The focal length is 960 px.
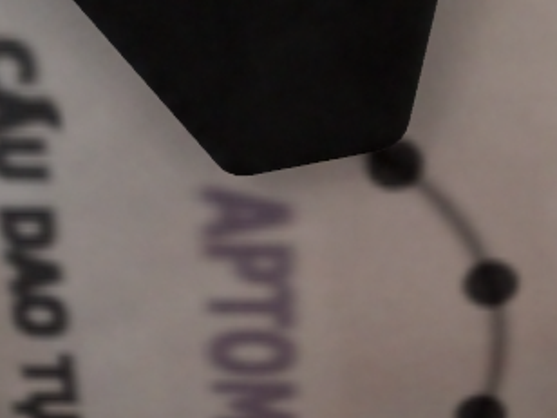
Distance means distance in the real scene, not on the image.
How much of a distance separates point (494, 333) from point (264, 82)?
32 millimetres

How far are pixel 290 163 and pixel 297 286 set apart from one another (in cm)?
1.4

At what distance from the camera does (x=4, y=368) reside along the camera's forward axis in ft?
0.290

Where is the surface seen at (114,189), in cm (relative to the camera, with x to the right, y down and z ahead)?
(-1.3, -0.2, 7.9)

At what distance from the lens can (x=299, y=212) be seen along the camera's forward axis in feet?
0.259

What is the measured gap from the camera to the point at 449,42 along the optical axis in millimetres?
71

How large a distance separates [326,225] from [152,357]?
20 mm

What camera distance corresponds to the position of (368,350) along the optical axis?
85 millimetres

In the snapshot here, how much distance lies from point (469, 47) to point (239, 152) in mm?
19

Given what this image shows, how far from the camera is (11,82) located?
7.5cm

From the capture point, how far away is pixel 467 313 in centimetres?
8.3

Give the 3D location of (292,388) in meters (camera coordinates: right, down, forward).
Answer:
(0.001, 0.016, 0.087)

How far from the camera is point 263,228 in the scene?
80 mm

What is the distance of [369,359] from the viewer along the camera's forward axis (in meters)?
0.085

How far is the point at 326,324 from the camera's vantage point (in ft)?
0.275

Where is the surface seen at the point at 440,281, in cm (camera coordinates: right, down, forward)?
(1.4, 0.6, 8.1)
